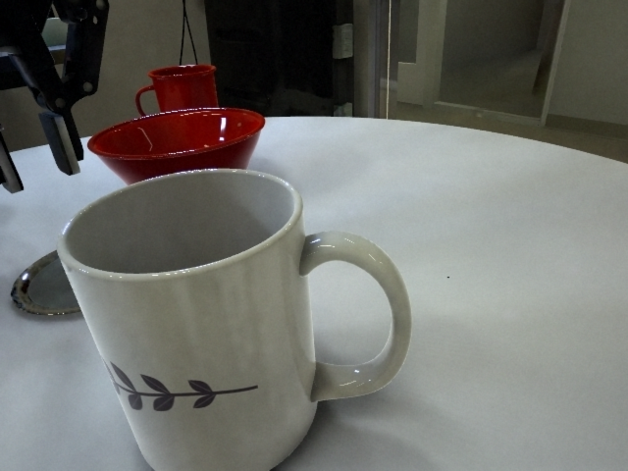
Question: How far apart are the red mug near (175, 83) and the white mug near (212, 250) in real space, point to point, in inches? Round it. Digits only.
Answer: 17

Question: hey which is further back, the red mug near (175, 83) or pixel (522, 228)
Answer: red mug near (175, 83)

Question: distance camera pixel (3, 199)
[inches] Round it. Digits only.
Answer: 17

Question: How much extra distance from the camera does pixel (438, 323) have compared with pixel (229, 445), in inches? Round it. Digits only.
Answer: 3

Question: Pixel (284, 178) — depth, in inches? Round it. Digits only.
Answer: 17

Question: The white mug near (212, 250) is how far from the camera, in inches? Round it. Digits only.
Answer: 8

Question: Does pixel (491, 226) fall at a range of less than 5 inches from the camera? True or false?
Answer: False.

